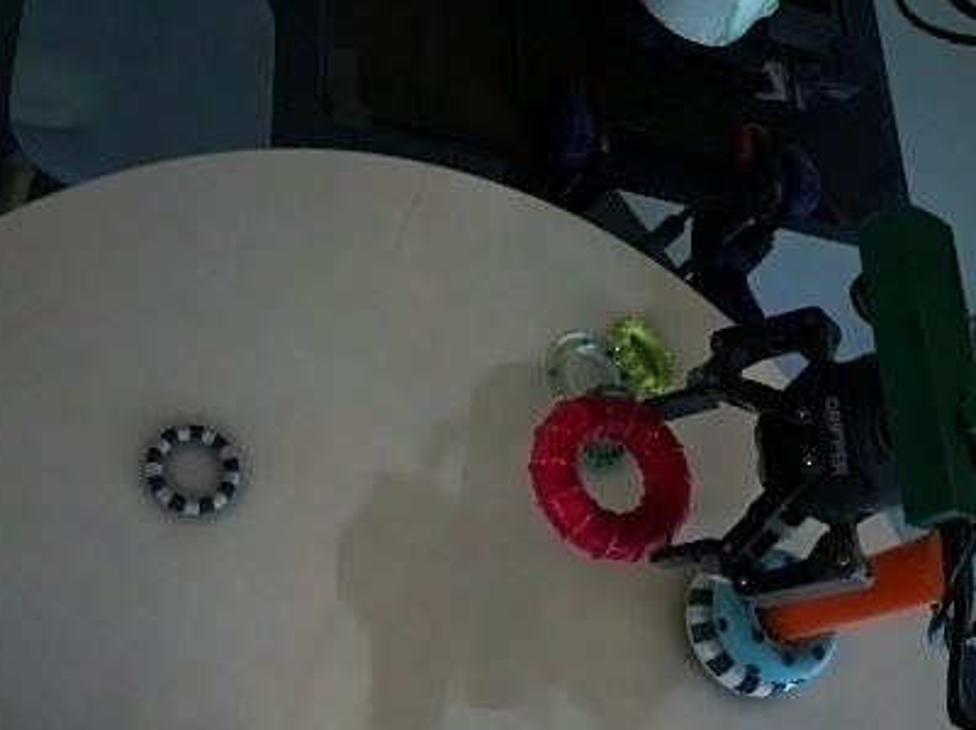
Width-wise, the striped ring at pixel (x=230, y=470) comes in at 6 cm.
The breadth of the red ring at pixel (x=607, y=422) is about 9 cm.
